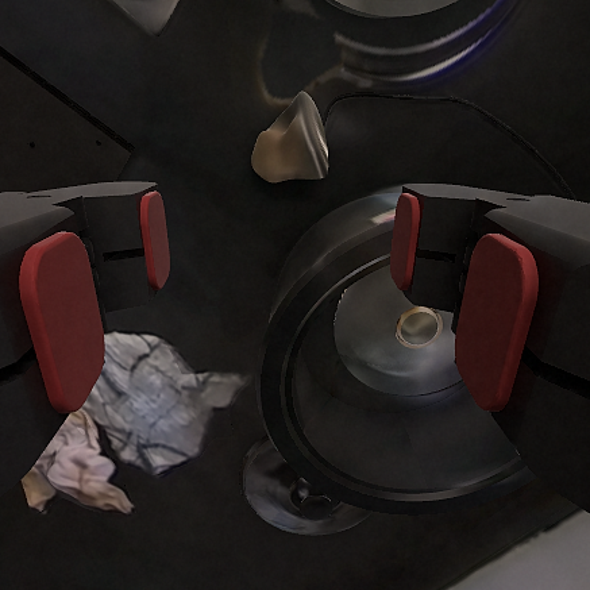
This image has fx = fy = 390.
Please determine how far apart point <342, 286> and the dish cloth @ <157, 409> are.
about 0.317 meters

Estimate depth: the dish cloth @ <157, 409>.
about 0.450 meters

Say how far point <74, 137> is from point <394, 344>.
about 0.671 meters

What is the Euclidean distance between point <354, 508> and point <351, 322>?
about 0.295 meters

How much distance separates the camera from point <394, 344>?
about 0.347 meters

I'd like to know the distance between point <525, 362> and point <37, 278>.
about 0.086 meters

